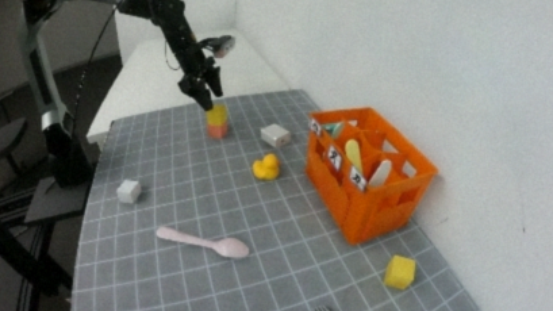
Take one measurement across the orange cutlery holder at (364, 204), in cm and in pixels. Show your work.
Actual span ≈ 24.1 cm
Edge pixels: (334, 109), (405, 225)
Span in pixels = √((405 − 334)² + (225 − 109)²) = 136 px
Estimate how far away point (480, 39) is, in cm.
26.8
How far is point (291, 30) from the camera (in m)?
0.816
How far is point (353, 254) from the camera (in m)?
0.402
